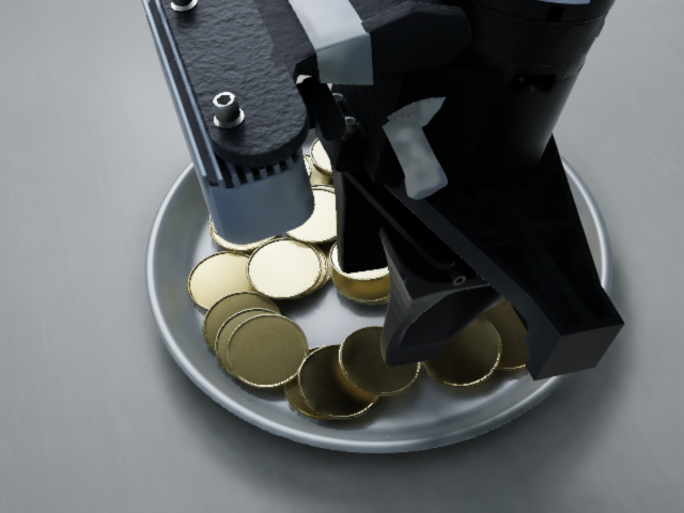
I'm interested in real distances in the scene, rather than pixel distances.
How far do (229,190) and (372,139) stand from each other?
6.5 cm

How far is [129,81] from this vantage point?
451mm

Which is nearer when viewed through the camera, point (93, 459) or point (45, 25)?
point (93, 459)

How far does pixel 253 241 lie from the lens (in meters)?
0.181

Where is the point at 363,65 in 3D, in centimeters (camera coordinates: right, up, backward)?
(0.5, 4.5, -18.7)

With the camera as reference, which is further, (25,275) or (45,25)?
(45,25)

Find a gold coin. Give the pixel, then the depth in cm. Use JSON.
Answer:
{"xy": [277, 344], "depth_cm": 33.0}

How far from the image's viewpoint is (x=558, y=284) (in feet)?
0.673

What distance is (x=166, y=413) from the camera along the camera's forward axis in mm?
322

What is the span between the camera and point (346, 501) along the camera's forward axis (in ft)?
0.972

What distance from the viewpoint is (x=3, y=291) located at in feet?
1.190

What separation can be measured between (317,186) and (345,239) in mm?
89

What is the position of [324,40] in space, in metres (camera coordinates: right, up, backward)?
(-0.004, 0.049, -0.182)

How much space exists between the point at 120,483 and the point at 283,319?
91mm

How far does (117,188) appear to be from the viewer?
40.0 centimetres

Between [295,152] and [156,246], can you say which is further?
[156,246]

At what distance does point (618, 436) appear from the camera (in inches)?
12.13

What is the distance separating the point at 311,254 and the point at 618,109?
187mm
